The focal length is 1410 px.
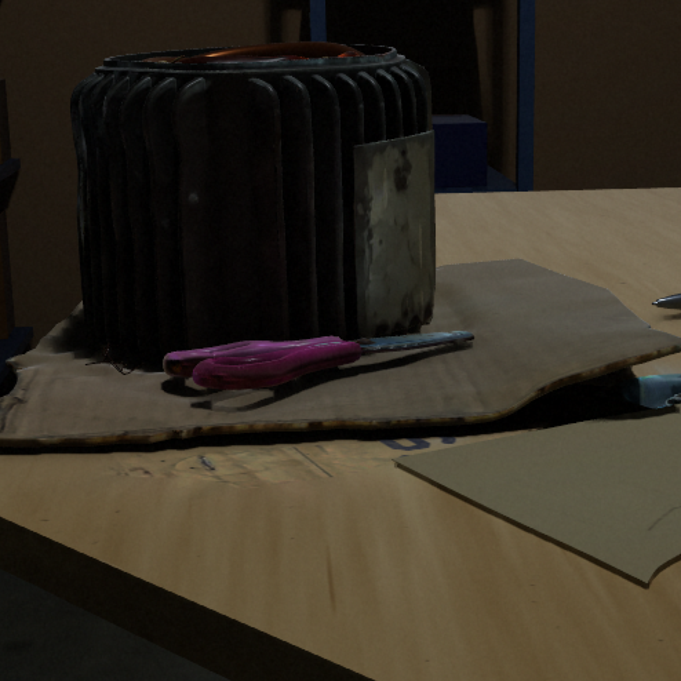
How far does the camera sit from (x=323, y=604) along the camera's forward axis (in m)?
0.37

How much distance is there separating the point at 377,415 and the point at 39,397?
0.440ft

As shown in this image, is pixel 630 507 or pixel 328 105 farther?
pixel 328 105

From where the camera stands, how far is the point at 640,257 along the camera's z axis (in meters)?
0.87

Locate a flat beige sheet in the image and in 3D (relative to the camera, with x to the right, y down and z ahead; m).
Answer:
[627, 473], at (0.094, 0.044, 0.459)

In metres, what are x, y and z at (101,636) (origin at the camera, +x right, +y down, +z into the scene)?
(-0.354, 0.438, 2.090)

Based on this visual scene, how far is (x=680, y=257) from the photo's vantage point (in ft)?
2.84

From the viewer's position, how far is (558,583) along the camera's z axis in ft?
1.23

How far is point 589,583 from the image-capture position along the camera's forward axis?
375 millimetres

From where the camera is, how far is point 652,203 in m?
1.11

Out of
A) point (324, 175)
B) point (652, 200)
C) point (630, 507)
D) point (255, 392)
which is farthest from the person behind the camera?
point (652, 200)

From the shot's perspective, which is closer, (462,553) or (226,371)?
(462,553)

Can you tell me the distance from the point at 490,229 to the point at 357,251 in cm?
41.9

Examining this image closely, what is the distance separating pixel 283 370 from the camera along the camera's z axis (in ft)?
1.75

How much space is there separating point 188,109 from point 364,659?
0.973 ft

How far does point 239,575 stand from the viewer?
38.7 centimetres

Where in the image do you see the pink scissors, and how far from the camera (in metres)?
(228,361), 0.541 metres

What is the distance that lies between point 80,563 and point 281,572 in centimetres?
6.1

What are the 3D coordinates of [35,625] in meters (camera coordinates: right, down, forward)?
(-0.460, 0.429, 2.130)
